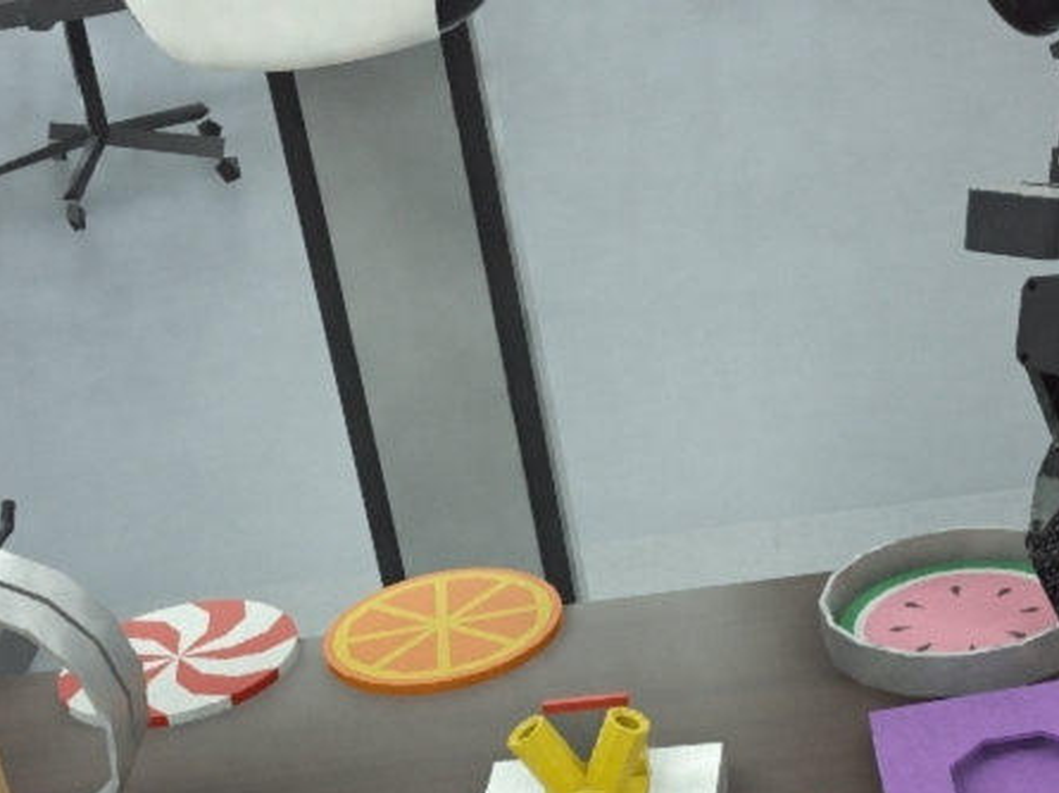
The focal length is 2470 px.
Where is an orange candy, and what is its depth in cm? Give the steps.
Position in the image: (379, 648)
Endpoints: (324, 655), (561, 608)
Apparent size = √((561 − 324)² + (655 − 608)²) = 242 px
Real size ≈ 13.1 cm
Depth = focal length × real size ÷ apparent size = 2470 × 13.1 ÷ 242 = 133.7 cm
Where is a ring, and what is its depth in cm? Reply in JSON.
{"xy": [872, 665], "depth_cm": 122.4}
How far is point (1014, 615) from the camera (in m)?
1.27
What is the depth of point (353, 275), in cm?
176.5
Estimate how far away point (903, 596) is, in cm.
130.3
